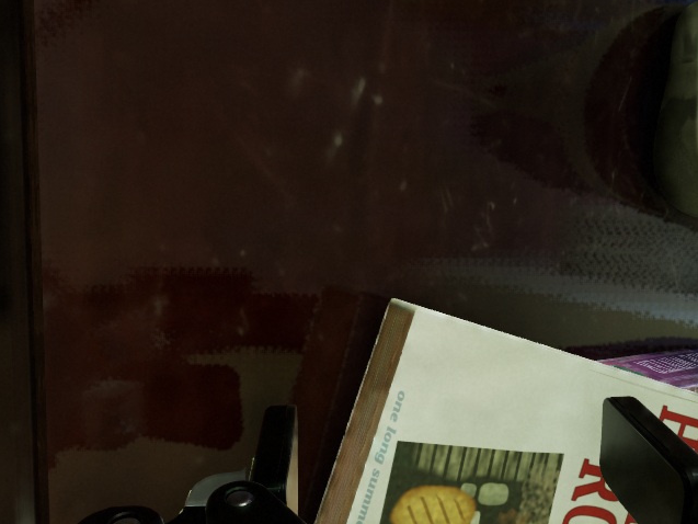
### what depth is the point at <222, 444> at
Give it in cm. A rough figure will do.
Approx. 16cm.

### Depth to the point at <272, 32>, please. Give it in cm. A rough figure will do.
Approx. 15cm.

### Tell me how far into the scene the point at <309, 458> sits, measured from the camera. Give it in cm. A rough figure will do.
Approx. 18cm.

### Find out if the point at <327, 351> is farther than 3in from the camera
Yes.

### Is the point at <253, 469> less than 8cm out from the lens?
No.

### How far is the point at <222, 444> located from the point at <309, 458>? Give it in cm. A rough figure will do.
Approx. 3cm.

